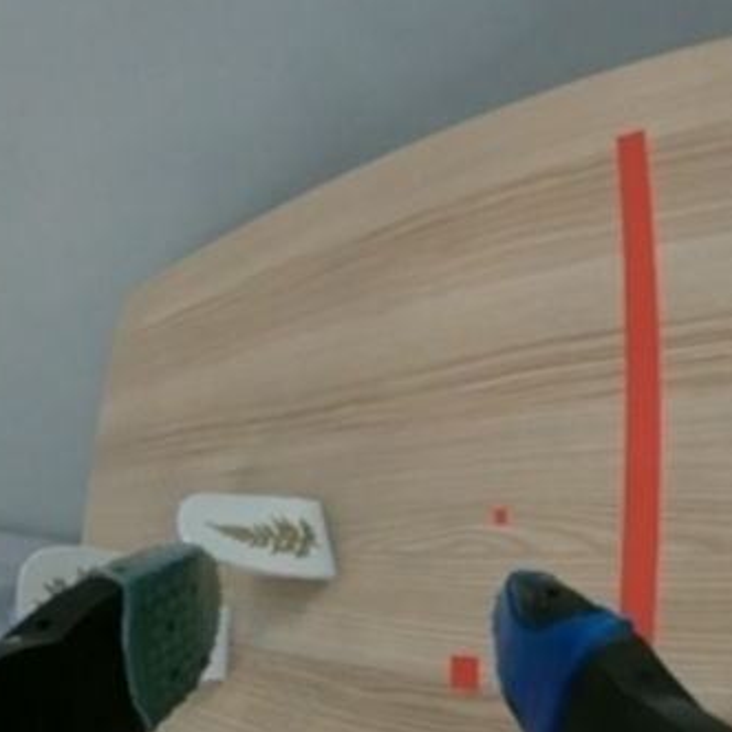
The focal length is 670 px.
How far is the white card at 221,528 from where the picture was taken?
~395 millimetres

what depth is point 636,73 at
~401 millimetres

What's the depth of point 20,708 in this frame?
~68 millimetres

Quick one: depth of point 208,417?
~608 millimetres

